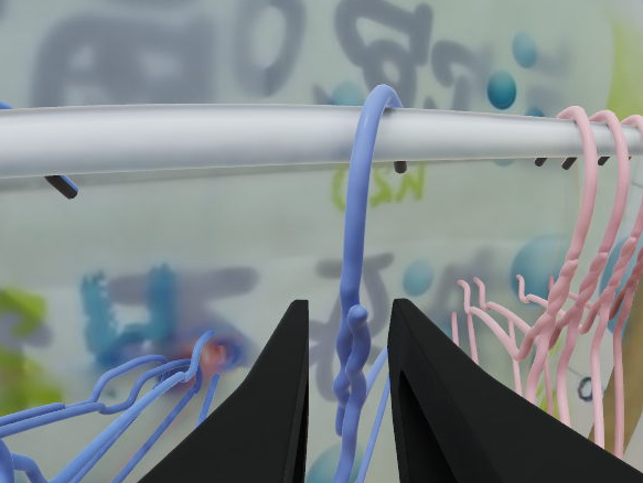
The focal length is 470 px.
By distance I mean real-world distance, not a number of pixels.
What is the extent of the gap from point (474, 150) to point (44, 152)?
0.311 feet

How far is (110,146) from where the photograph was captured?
0.072 metres

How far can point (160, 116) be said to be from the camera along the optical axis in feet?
0.249

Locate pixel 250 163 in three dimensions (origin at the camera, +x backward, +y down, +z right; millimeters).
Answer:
(-87, -15, -14)

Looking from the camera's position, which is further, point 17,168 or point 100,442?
point 100,442

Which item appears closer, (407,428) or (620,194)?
(407,428)

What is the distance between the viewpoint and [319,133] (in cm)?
8.9

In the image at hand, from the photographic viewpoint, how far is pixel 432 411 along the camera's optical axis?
6.3 centimetres

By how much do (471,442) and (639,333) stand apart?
238mm

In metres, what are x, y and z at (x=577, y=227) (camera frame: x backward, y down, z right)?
(-0.126, -0.002, 0.077)

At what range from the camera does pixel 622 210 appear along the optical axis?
131 millimetres

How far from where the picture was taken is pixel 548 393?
29.2 centimetres

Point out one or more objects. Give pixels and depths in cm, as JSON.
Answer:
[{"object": "pink hanger", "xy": [635, 276], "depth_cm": 17.8}, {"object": "blue hanger", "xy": [355, 314], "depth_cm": 9.5}, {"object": "clothes rack", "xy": [261, 132], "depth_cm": 8.4}]

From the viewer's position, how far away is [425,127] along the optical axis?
0.329ft

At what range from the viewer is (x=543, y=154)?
4.92 inches

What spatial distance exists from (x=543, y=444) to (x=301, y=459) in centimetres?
4.6
